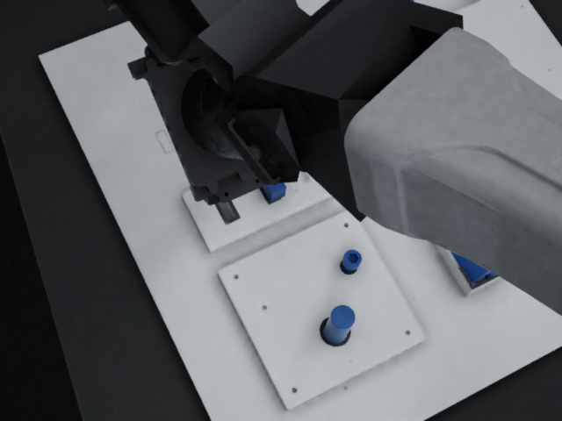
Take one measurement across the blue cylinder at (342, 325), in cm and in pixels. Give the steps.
Actual size ≈ 1.7 cm
Endpoints: (328, 318), (350, 329)
Apparent size = √((350 − 328)² + (329 − 318)²) = 25 px
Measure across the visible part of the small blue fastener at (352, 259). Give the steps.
Actual size ≈ 1.5 cm
Endpoints: (352, 250), (352, 271)
Apparent size = 271 − 250 = 21 px
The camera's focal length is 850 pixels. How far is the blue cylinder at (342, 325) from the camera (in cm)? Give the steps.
Distance from the camera = focal length × actual size / apparent size = 850 × 1.7 / 25 = 57.8 cm
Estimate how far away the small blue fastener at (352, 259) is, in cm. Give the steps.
Distance from the camera = focal length × actual size / apparent size = 850 × 1.5 / 21 = 60.7 cm
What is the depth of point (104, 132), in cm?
65.4
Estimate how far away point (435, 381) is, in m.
0.597
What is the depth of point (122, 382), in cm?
59.1
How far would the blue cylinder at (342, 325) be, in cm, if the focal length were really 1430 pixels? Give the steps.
Distance from the camera = focal length × actual size / apparent size = 1430 × 1.7 / 25 = 97.2 cm
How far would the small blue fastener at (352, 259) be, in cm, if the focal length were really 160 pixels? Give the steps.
Distance from the camera = focal length × actual size / apparent size = 160 × 1.5 / 21 = 11.4 cm
